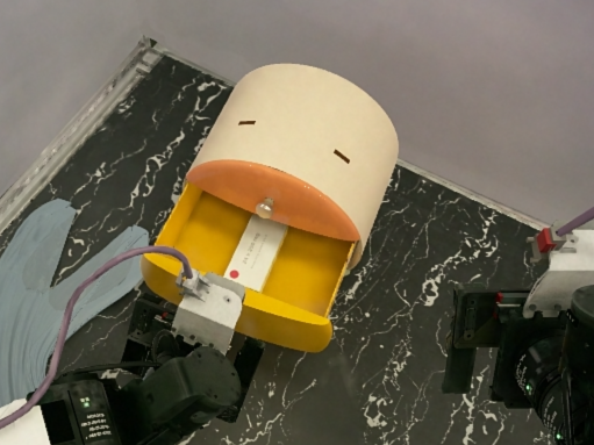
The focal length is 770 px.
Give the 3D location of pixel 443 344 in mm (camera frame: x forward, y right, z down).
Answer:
(1047, 198, 165)

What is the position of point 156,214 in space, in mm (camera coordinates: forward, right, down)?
(1109, -203, -12)

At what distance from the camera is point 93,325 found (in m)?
1.014

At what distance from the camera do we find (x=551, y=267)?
56.6 centimetres

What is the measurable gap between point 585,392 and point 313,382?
53.5 centimetres

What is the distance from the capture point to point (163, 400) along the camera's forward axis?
2.062 feet

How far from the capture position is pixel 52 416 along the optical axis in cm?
60.4

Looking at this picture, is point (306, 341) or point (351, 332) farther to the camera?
point (351, 332)

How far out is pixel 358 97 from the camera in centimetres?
94.2

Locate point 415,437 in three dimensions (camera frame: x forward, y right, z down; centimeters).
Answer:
(97.8, 15.0, 27.2)

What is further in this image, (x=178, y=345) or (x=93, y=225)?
(x=93, y=225)

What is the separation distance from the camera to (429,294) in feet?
3.557

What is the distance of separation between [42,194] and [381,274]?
50.1cm

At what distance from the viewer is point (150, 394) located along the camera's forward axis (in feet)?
2.095

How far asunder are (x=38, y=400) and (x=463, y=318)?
0.339 m

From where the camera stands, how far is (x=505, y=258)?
1.126m

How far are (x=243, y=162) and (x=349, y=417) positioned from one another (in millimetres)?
359

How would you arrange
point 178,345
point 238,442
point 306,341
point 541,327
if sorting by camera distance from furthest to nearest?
1. point 238,442
2. point 306,341
3. point 178,345
4. point 541,327

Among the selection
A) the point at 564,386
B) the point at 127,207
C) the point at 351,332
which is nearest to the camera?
the point at 564,386

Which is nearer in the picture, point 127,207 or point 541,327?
point 541,327

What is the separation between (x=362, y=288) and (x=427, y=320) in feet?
0.323

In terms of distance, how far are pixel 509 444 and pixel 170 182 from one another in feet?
1.937

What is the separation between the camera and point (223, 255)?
0.974m
